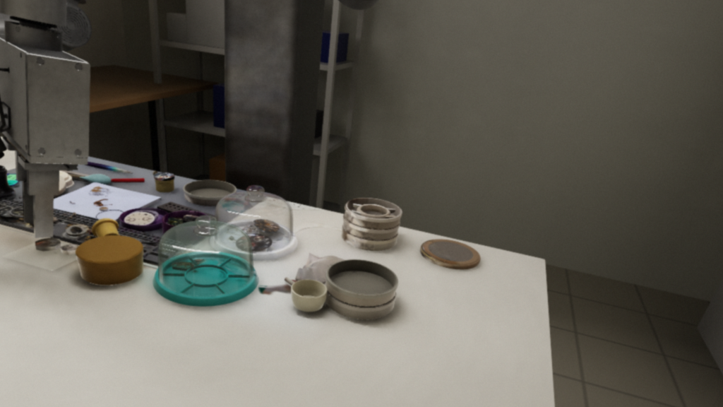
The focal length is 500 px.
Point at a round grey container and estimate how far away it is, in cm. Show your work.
Pixel: (364, 282)
Edge pixels: (326, 278), (397, 286)
Apparent size = sqrt((397 - 326)**2 + (286 - 278)**2) = 71 px
Physical size ~ 6.6 cm
Distance from the camera = focal length * physical size / apparent size = 500 * 6.6 / 71 = 46.5 cm
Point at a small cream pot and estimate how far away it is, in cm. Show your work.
Pixel: (306, 292)
Edge pixels: (291, 295), (326, 295)
Apparent size = 326 - 291 = 35 px
Physical size ~ 3.2 cm
Distance from the camera = focal length * physical size / apparent size = 500 * 3.2 / 35 = 45.7 cm
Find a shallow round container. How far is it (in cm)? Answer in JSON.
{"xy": [202, 192], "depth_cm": 67.9}
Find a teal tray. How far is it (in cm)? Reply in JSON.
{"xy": [198, 299], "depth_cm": 43.8}
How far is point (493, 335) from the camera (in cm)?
45.1
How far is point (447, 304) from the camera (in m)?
0.49
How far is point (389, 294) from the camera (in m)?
0.45
